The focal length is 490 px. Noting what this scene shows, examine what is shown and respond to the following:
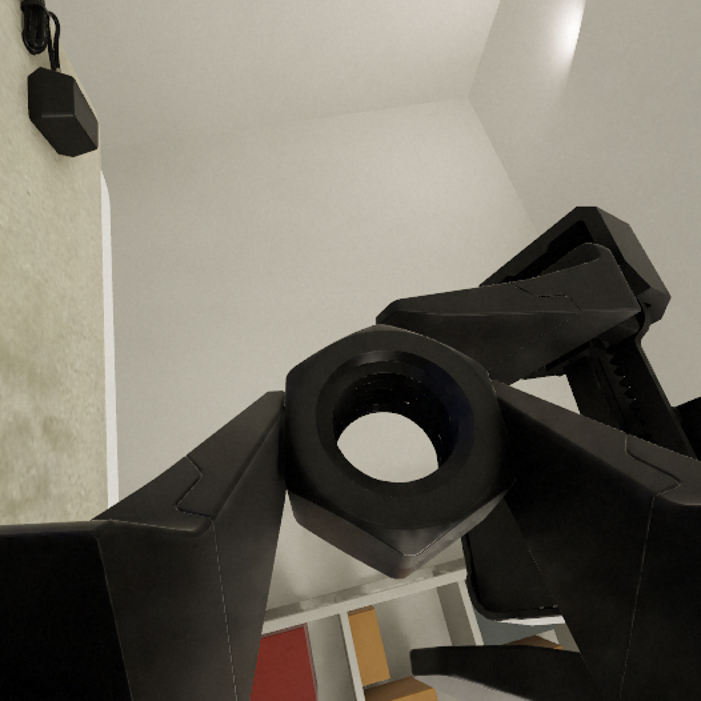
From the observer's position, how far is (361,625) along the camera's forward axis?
6.018 feet

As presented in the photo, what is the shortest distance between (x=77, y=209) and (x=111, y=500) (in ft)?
1.02

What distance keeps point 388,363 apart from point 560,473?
3.8 centimetres

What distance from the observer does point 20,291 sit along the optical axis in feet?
0.90

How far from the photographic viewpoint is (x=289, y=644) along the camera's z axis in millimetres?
1751

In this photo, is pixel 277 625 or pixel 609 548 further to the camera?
pixel 277 625

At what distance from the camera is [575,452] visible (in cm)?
7.6

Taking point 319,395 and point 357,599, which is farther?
point 357,599

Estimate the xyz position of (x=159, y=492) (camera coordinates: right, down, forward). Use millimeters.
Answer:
(-25, 18, 65)

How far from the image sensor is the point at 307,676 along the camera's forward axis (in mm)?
1723

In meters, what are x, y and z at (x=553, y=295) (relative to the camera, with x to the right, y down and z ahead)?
(0.057, -0.017, 0.139)

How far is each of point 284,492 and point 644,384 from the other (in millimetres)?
118

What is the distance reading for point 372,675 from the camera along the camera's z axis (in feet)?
5.88

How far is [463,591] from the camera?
1.82 meters

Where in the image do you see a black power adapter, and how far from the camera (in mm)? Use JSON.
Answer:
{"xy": [63, 120], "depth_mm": 321}

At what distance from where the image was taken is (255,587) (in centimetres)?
7.9

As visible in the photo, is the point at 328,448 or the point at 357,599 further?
the point at 357,599

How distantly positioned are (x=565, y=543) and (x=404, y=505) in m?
0.03
